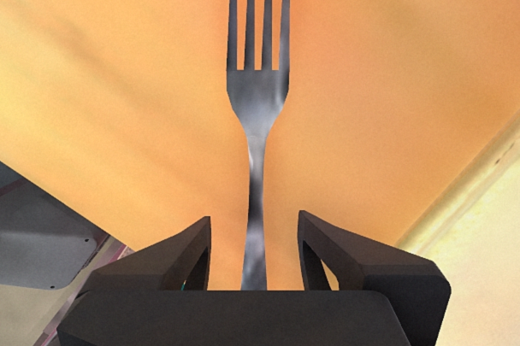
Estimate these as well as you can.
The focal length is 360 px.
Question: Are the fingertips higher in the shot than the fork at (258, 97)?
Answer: No

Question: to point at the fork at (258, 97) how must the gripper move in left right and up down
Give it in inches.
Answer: 0 in right, 2 in up

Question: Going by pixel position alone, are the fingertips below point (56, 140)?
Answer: Yes

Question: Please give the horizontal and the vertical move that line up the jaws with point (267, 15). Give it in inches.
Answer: 0 in right, 3 in up

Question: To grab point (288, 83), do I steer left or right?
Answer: Right

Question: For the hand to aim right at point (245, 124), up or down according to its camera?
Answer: Up

